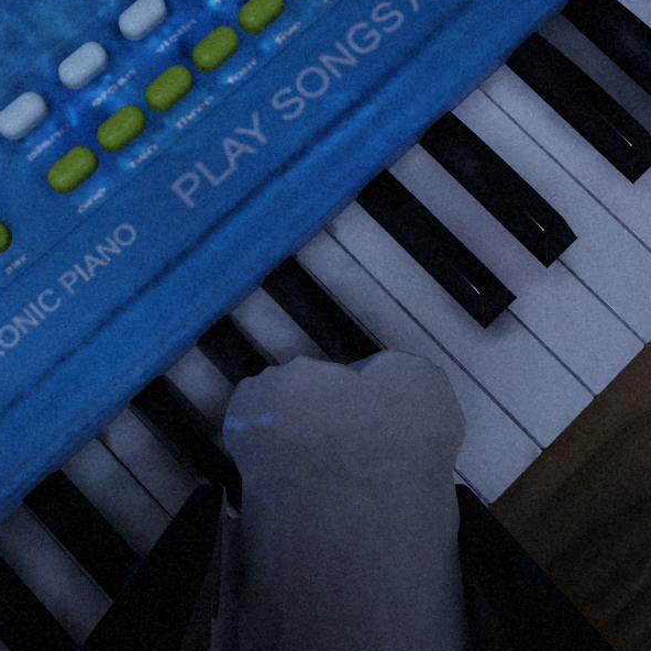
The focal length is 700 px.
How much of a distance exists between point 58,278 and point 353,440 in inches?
3.09

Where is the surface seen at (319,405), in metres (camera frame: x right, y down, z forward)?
(-0.001, 0.010, 0.087)

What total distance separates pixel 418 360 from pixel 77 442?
0.246 feet

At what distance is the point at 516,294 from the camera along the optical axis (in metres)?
0.15

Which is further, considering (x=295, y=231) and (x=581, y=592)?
(x=581, y=592)

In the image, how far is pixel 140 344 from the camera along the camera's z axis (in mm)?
136

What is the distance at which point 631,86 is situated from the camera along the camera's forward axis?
167 mm

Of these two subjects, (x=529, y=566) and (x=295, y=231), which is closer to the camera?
(x=529, y=566)

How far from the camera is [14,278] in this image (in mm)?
135

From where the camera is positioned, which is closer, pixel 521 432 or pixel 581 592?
pixel 521 432

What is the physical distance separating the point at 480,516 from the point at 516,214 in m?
0.08

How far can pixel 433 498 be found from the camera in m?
0.09

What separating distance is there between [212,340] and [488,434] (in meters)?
0.06

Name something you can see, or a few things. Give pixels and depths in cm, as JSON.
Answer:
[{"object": "small white cylinder", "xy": [351, 488], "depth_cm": 8.6}]

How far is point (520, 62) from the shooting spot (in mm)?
163

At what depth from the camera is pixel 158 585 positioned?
81mm

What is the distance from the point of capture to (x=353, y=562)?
8.4 cm

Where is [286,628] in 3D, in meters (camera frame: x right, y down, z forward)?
(-0.005, 0.037, 0.084)
